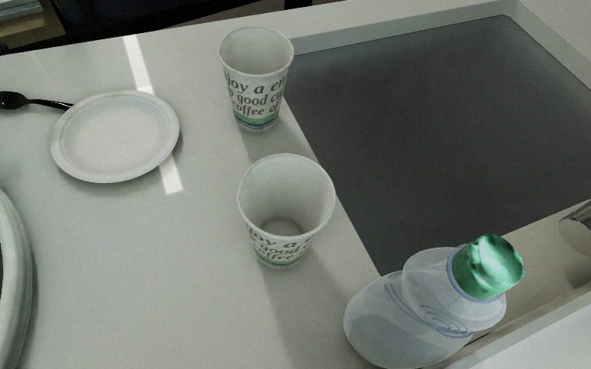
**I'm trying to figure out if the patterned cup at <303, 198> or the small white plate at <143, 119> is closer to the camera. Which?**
the patterned cup

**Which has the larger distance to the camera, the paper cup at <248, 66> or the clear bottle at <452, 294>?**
the paper cup

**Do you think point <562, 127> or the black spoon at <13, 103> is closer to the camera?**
the black spoon at <13, 103>

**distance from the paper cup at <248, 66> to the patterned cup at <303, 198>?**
20.8 centimeters

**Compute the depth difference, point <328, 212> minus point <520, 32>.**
-44.0 centimeters

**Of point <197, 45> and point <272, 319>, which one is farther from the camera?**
point <197, 45>

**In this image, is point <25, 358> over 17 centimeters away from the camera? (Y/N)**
Y

